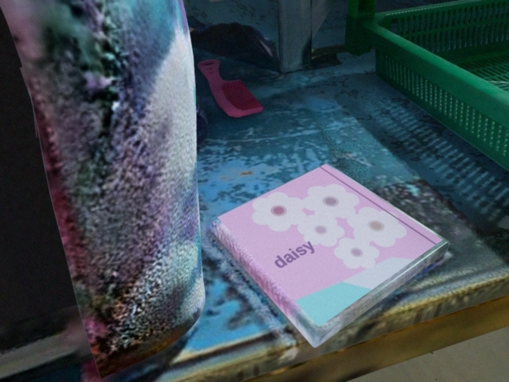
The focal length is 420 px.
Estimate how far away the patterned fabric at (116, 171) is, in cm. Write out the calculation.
Real span ≈ 4.9 cm
Edges: (49, 189), (196, 151)
Span in the image = √((196 - 49)² + (189 - 151)²) = 152 px
Depth = focal length · real span / span in the image = 420 · 4.9 / 152 = 13.5 cm
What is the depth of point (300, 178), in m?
0.30
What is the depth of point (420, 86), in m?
0.37
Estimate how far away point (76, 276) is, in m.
0.15
